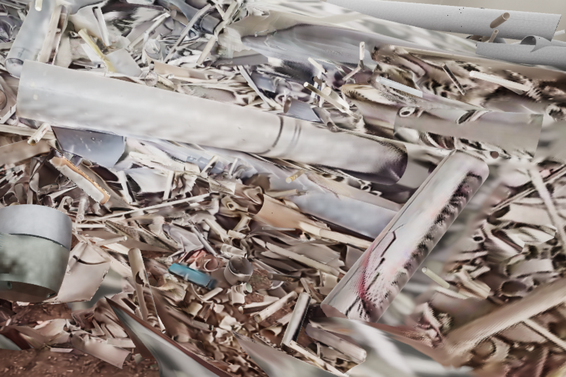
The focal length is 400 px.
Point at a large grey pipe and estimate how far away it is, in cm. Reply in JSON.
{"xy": [158, 116], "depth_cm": 128.1}
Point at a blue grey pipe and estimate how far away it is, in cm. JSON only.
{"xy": [342, 205], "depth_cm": 152.5}
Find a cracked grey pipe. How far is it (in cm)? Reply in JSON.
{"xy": [374, 282], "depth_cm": 114.1}
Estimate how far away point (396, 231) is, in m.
1.231
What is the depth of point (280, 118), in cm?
141.9
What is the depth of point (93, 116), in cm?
124.6
